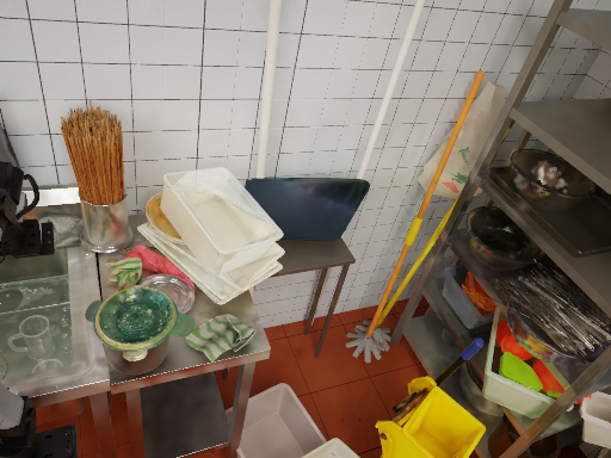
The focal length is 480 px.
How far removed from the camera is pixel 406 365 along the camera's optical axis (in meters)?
2.305

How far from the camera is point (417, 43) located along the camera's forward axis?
5.009 feet

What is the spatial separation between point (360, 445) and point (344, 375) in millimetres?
323

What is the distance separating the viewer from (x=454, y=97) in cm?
174.4

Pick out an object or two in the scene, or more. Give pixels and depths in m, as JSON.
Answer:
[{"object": "green container lid", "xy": [117, 326], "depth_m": 1.093}, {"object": "white plastic container", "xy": [217, 177], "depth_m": 1.497}, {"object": "yellow plastic container", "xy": [431, 425], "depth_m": 1.620}, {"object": "pink cloth", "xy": [155, 264], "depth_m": 1.372}, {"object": "steel chopstick holder", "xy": [104, 221], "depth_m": 1.342}]

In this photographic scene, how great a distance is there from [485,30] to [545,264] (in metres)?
0.917

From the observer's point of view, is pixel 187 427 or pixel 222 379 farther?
pixel 222 379

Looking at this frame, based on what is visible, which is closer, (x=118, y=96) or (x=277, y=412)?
(x=118, y=96)

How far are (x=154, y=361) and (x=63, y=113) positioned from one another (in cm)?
69.3

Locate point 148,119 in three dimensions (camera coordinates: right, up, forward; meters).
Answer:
(-0.447, 0.311, 1.365)

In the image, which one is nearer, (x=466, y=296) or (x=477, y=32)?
(x=477, y=32)

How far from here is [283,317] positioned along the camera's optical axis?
7.577 feet

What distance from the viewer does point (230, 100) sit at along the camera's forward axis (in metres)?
1.420

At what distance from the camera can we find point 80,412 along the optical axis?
4.192 ft

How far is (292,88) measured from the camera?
1.471 meters

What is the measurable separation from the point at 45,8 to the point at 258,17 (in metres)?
0.507

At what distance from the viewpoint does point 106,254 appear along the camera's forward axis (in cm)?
140.4

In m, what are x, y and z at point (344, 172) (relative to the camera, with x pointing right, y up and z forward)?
(0.145, 0.213, 1.796)
